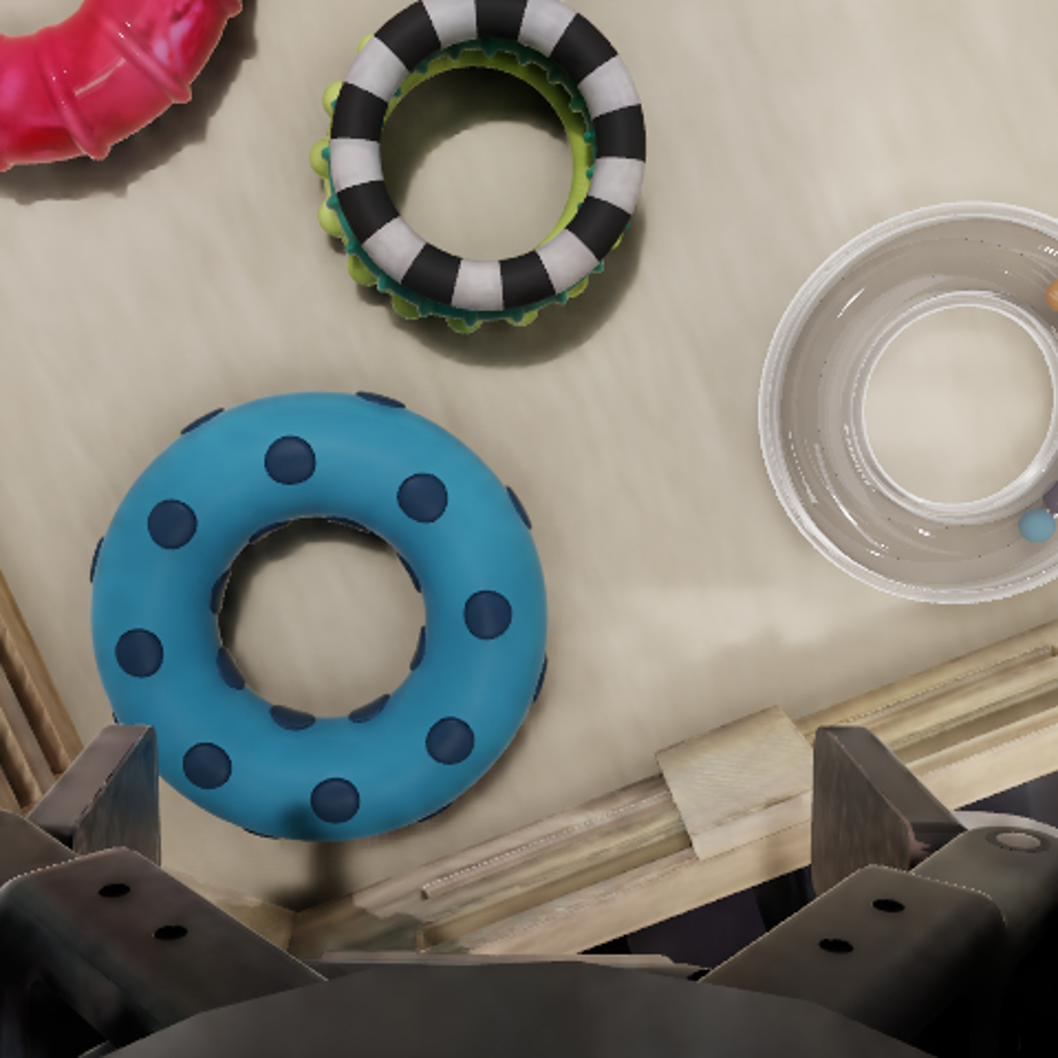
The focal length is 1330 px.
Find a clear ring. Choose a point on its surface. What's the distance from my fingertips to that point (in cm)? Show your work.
Where the fingertips would meet: at (485, 786), depth ≈ 18.7 cm
Clear ring: at (827, 455), depth ≈ 27.3 cm
Ahead = object depth - fingertip depth = 27.3 - 18.7 = 8.6 cm
Right of the fingertips ≈ 7.1 cm
Down from the fingertips ≈ -5.1 cm
Distance = sqrt(ahead^2 + right^2 + down^2) = sqrt(8.6^2 + 7.1^2 + (-5.1)^2) = 12.3 cm
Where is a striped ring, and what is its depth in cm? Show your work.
Pixel: (393, 40)
Edge pixels: (331, 155), (645, 155)
Size in pixels = 645 - 331 = 314 px
True size ≈ 5.9 cm
Depth = focal length * true size / size in pixels = 1330 * 5.9 / 314 = 25.0 cm
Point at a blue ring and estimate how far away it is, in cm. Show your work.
Pixel: (455, 691)
Edge pixels: (157, 454), (480, 776)
Size in pixels = sqrt((480 - 157)^2 + (776 - 454)^2) = 456 px
True size ≈ 9.4 cm
Depth = focal length * true size / size in pixels = 1330 * 9.4 / 456 = 27.4 cm
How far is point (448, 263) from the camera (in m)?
0.255
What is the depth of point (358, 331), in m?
0.290
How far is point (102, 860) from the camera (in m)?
0.111
